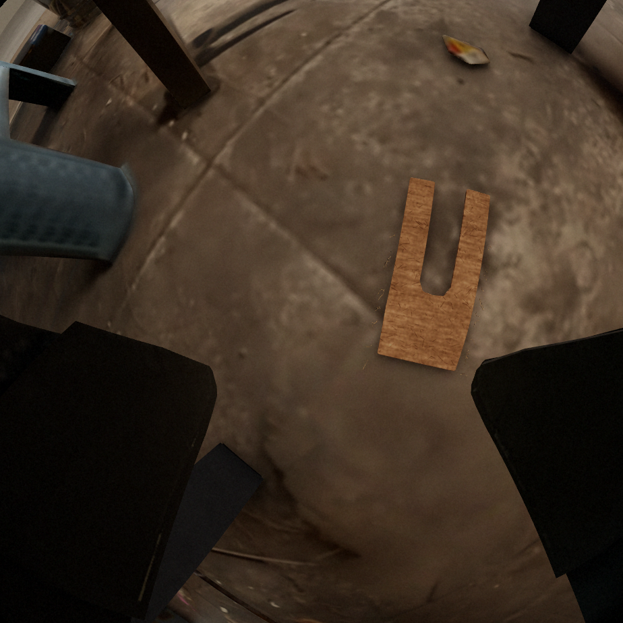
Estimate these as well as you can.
the small yellow scrap @ [467, 51] distance to camera - 5 inches
the surface at [195, 396] distance to camera - 3 inches
the surface at [26, 194] distance to camera - 5 inches
the surface at [442, 300] distance to camera - 6 inches
lens-to-surface at [173, 379] distance - 2 inches
the surface at [18, 379] vs the surface at [501, 410] nearer - The surface at [18, 379]
